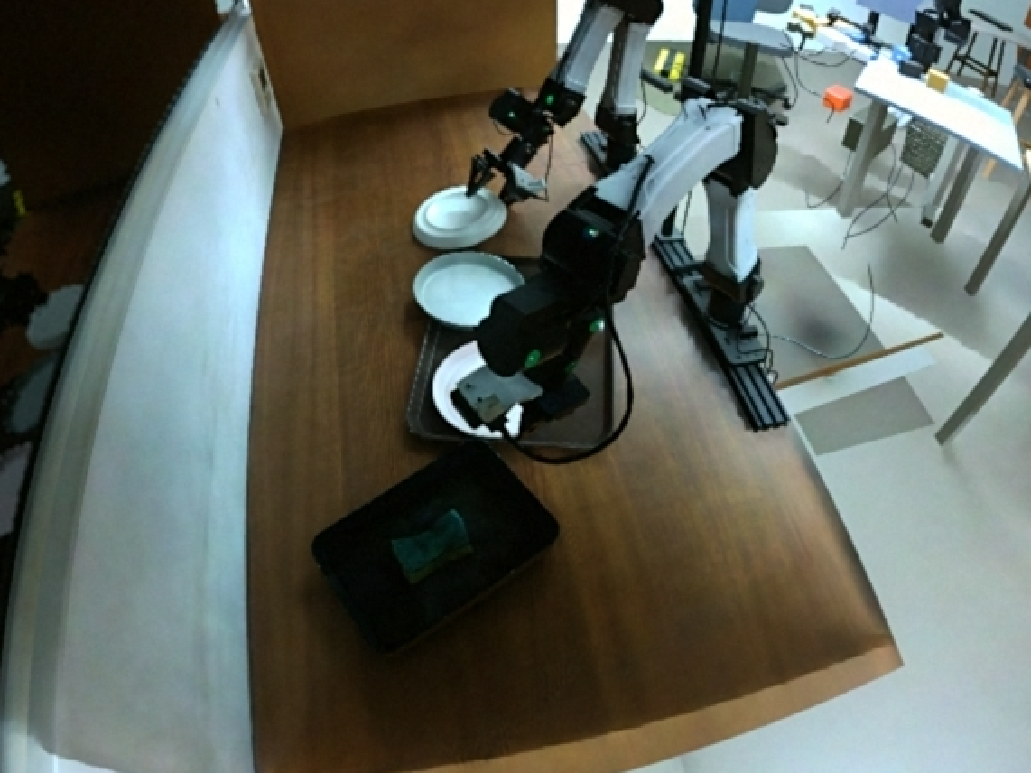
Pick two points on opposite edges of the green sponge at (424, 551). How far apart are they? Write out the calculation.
Actual size ≈ 9.1 cm
Edge pixels: (399, 564), (465, 530)
Size in the image = sqrt((465 - 399)^2 + (564 - 530)^2) = 74 px
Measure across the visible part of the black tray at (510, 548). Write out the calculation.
Actual size ≈ 27.2 cm
Edge pixels: (343, 604), (527, 486)
Size in the image = sqrt((527 - 343)^2 + (604 - 486)^2) = 219 px
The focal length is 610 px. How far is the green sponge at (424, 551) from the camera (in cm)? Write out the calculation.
Distance = focal length * actual size / size in the image = 610 * 9.1 / 74 = 75.0 cm
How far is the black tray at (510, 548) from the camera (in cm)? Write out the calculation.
Distance = focal length * actual size / size in the image = 610 * 27.2 / 219 = 75.8 cm
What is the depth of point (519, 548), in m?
0.758
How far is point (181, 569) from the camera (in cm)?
57.9
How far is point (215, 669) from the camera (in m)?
0.603
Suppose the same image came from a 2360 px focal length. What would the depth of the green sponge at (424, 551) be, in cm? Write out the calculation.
Distance = focal length * actual size / size in the image = 2360 * 9.1 / 74 = 290.2 cm
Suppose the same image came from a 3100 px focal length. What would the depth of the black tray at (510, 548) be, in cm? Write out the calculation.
Distance = focal length * actual size / size in the image = 3100 * 27.2 / 219 = 385.0 cm
